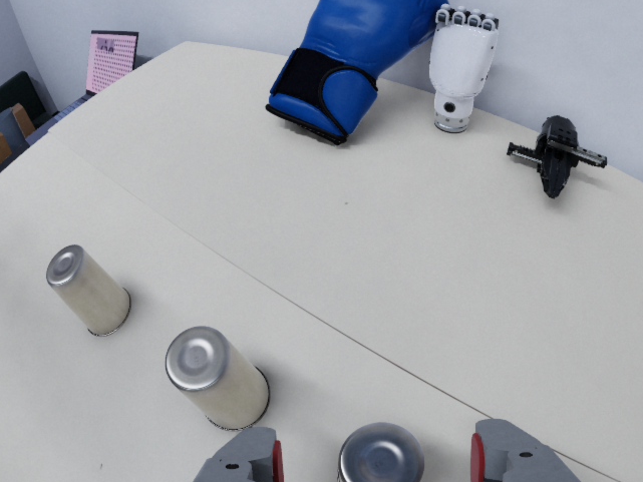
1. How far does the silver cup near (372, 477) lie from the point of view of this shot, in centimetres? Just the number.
17.3
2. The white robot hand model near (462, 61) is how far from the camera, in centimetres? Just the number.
40.6
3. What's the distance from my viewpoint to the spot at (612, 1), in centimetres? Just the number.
29.7
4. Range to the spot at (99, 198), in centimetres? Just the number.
48.3
